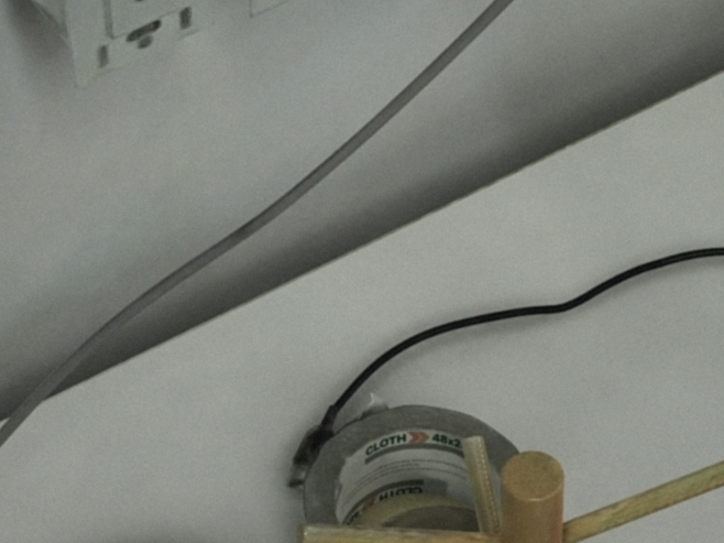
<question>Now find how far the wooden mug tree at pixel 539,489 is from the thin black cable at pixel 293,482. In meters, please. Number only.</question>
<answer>0.44</answer>
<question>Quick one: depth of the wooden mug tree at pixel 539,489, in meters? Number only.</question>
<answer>1.47</answer>
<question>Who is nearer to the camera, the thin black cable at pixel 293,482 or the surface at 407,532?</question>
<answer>surface at 407,532</answer>
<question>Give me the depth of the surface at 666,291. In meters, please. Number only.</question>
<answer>1.98</answer>
